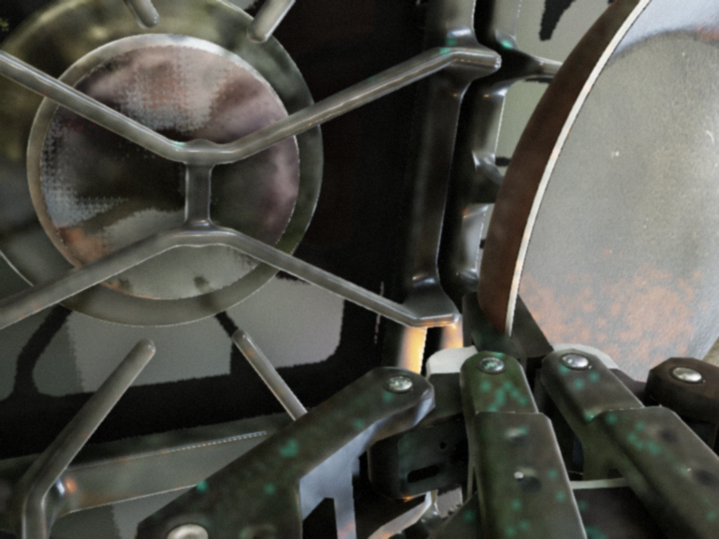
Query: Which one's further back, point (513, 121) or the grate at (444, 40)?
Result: point (513, 121)
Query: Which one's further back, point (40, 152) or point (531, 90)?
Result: point (531, 90)
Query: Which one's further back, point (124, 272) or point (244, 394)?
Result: point (244, 394)
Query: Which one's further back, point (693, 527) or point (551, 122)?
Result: point (551, 122)
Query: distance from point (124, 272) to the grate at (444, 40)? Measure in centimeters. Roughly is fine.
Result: 15 cm
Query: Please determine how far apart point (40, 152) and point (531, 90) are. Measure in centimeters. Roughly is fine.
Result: 22 cm
